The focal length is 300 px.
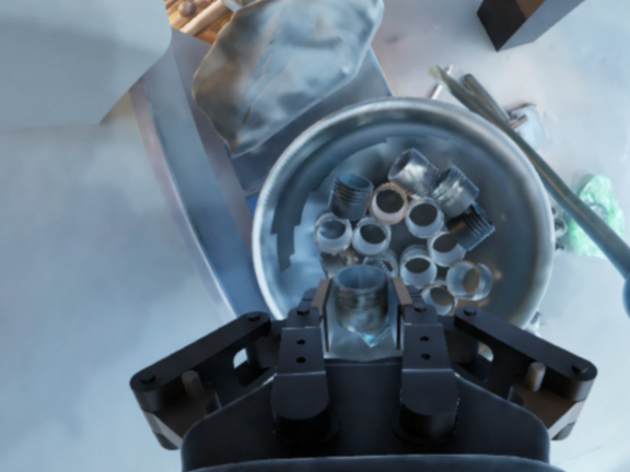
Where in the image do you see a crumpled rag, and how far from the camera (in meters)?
[338, 11], 0.141 meters

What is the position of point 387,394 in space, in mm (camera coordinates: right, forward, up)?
(17, 65, -39)

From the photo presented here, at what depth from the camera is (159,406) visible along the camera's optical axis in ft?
0.220

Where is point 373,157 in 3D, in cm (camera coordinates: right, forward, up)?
(4.3, 21.7, 5.9)

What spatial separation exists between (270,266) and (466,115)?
157 millimetres

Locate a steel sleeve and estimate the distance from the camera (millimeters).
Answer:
(369,309), 141 millimeters

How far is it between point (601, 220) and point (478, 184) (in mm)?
97

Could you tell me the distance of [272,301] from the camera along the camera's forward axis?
0.212 meters

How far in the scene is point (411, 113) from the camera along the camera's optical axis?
15.2 cm

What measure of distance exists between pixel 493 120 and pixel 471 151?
0.087m

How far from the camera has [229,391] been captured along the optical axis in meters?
0.090

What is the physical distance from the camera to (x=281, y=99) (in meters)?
0.172

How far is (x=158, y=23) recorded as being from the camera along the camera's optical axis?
108 millimetres

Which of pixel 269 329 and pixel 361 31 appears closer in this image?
pixel 269 329

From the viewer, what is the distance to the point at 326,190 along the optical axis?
0.232 meters

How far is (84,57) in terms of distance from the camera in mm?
88

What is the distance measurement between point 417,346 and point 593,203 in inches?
39.45

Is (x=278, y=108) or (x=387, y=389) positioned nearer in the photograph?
(x=387, y=389)

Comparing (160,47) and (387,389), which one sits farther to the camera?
(160,47)
